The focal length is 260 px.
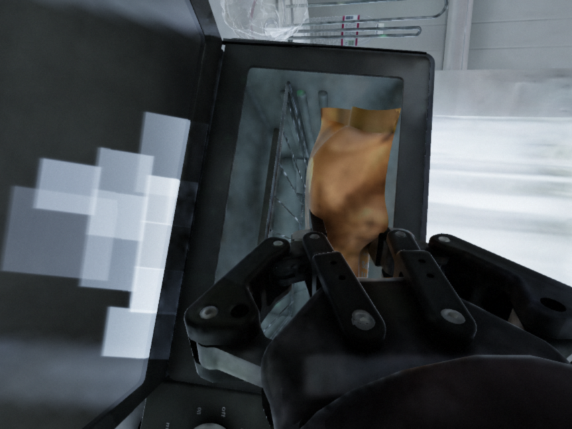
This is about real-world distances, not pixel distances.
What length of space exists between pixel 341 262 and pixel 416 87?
191 millimetres

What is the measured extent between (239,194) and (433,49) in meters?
0.90

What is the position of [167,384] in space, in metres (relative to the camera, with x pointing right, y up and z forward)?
(-0.088, -0.126, 0.190)

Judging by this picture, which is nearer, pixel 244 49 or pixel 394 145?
pixel 244 49

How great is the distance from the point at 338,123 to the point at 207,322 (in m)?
0.18

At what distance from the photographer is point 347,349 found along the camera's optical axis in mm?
69

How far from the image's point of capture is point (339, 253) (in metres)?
0.10

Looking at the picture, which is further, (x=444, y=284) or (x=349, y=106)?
(x=349, y=106)

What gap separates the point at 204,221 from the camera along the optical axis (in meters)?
0.21

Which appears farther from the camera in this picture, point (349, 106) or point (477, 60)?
point (477, 60)

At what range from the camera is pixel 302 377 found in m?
0.06

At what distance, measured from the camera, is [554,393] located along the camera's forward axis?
33 mm

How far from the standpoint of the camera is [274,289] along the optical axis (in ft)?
0.41

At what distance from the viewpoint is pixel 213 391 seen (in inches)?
7.36

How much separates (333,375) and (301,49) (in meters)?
0.24

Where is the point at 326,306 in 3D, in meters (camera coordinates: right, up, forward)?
(0.013, -0.031, 0.085)

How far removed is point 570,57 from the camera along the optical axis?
720 millimetres
